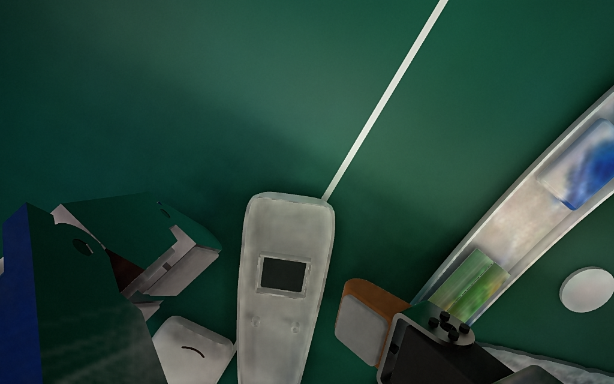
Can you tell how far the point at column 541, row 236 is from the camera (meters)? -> about 0.185 m
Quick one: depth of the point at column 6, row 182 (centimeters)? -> about 17.8 cm
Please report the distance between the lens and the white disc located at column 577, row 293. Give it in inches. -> about 7.8 in
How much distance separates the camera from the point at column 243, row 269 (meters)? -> about 0.189 m
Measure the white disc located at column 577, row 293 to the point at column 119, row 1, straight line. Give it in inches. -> about 9.6 in
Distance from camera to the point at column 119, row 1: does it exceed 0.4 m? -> no
